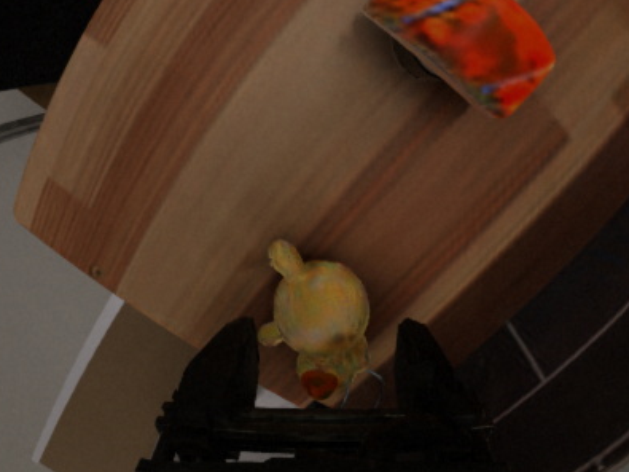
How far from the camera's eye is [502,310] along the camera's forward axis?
7.23 inches

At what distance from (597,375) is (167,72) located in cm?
21.2

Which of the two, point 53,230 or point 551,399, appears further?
point 53,230

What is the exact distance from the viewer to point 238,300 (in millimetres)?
186

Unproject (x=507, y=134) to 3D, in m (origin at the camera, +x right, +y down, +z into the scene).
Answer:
(0.081, -0.045, 0.151)

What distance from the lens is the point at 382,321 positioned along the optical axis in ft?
0.616

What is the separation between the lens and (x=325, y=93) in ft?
0.488

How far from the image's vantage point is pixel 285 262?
0.496ft

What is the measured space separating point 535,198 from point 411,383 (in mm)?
110

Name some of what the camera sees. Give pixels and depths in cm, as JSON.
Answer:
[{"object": "yellow plush duck", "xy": [316, 318], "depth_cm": 14.3}, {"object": "orange salmon sushi", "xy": [478, 47], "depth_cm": 9.2}]

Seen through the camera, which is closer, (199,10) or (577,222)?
(199,10)

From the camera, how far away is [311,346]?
14.8 centimetres

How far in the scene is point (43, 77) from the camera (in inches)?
19.21

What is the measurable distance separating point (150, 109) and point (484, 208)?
0.494 feet

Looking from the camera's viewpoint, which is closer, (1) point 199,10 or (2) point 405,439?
(2) point 405,439

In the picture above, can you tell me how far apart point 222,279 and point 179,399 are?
88 mm

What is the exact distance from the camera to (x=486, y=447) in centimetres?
8.9

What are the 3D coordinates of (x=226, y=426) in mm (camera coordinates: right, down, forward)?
(-25, 53, 99)
